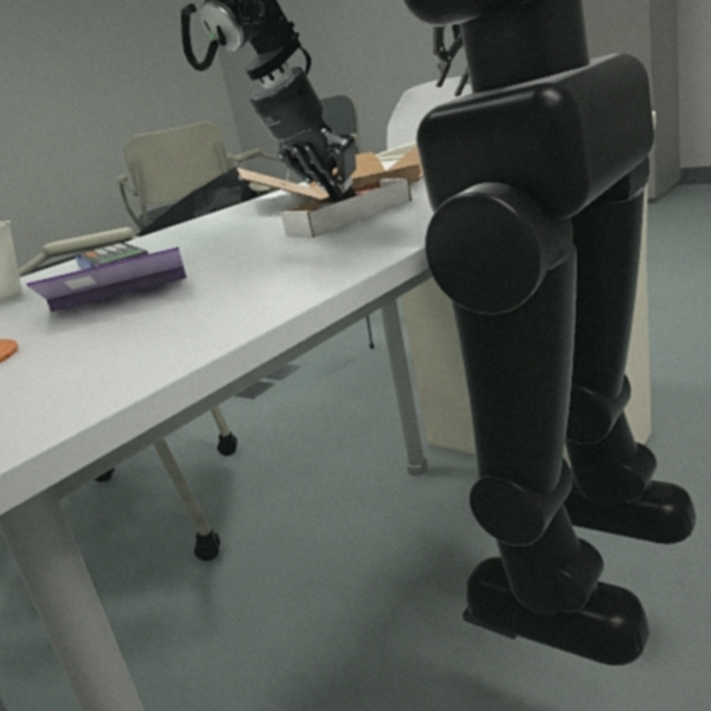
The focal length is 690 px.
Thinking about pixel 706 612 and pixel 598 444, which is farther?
pixel 706 612

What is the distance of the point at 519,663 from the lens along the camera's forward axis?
1127 mm

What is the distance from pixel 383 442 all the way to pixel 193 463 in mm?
550

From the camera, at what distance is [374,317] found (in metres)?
2.860

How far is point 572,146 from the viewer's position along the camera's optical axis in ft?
2.009

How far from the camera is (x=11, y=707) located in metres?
1.255

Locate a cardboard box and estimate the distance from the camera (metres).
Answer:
(372, 200), 0.920 metres

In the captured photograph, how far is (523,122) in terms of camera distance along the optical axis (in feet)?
2.012

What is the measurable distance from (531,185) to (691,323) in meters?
1.828

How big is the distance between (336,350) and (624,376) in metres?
1.667

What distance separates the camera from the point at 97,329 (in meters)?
0.657

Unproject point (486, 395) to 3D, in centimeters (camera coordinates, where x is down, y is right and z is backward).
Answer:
(4.3, 14.2, -74.3)

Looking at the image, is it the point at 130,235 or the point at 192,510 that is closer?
the point at 192,510

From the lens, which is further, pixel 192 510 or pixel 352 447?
pixel 352 447

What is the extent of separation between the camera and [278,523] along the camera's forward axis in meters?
1.621

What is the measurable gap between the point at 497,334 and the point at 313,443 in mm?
1313

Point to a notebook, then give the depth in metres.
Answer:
(146, 277), 0.772 metres

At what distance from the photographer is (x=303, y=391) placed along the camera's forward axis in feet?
7.545

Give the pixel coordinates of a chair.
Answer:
(212, 542)

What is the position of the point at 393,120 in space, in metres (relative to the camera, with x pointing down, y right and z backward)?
(-0.907, 0.147, -2.622)
